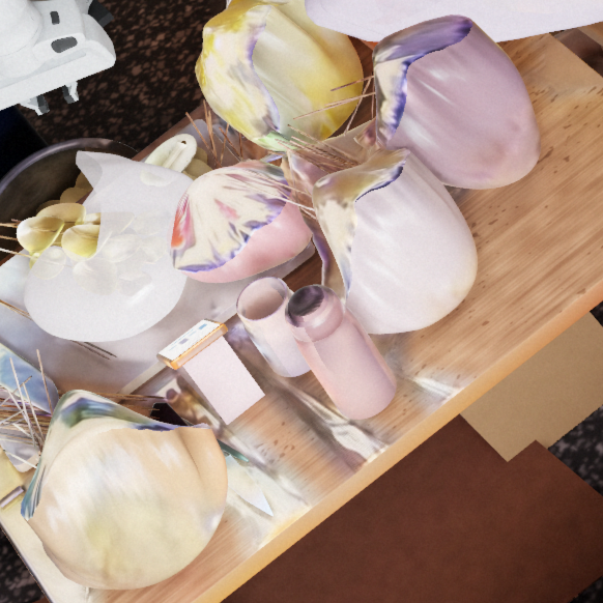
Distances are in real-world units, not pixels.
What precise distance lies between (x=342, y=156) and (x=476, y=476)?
51.8cm

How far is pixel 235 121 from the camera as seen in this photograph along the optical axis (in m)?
3.123

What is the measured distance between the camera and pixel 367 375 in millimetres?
2816

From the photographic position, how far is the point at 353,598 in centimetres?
324.4

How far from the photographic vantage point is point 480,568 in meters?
3.194

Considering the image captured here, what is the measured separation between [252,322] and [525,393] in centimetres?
56.4

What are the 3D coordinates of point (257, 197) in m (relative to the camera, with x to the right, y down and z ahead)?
(-0.052, -0.123, 3.019)

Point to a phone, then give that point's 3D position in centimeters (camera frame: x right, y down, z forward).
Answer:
(176,349), at (-14.3, 5.5, 292.9)

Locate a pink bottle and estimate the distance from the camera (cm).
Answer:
(313,307), 275.0 cm

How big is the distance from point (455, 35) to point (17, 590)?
1.080 metres

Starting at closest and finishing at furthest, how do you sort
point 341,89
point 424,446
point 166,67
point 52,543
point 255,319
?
point 52,543, point 255,319, point 341,89, point 424,446, point 166,67

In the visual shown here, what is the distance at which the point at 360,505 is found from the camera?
3332 millimetres

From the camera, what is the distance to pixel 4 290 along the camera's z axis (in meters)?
3.213

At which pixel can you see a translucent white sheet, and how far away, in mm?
(131, 243), 3059 mm

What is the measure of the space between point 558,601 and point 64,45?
915mm

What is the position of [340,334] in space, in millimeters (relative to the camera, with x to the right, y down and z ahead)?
(42, 35, 2767)

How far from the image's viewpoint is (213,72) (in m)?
3.106

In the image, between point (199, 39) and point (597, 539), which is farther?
point (199, 39)

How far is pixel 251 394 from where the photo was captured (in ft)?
9.643

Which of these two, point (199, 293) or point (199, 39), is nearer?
point (199, 293)
